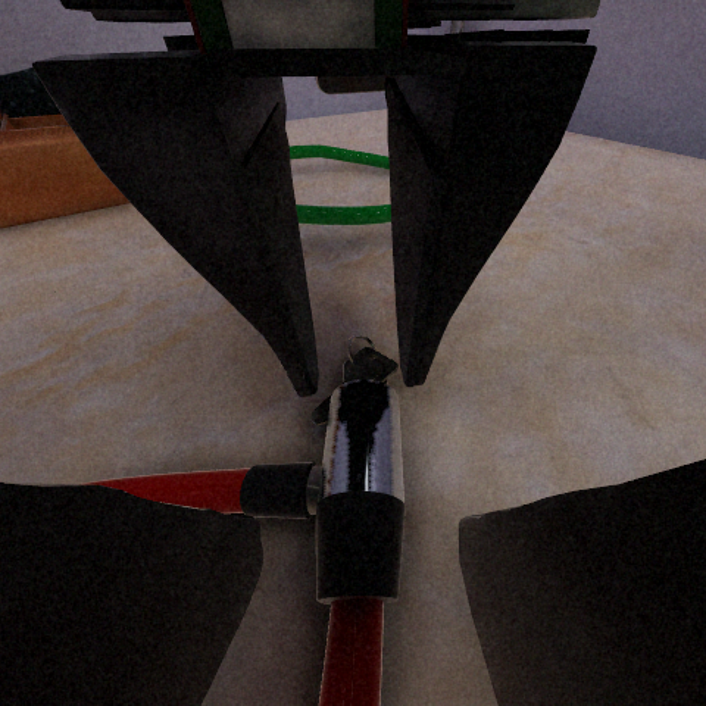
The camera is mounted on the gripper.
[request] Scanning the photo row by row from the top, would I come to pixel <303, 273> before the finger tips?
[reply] Yes
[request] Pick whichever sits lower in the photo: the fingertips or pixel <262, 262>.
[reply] The fingertips
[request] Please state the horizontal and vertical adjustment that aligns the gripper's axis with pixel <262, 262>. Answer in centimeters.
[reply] left by 2.0, then up by 5.4
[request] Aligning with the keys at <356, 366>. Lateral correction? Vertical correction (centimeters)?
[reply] left by 0.6, then up by 1.8
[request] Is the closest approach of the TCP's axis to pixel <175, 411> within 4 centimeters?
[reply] No
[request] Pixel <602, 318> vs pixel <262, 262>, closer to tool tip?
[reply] pixel <262, 262>
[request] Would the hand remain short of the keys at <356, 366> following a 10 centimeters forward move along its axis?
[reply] No
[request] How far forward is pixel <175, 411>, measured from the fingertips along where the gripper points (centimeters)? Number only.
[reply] 5.6
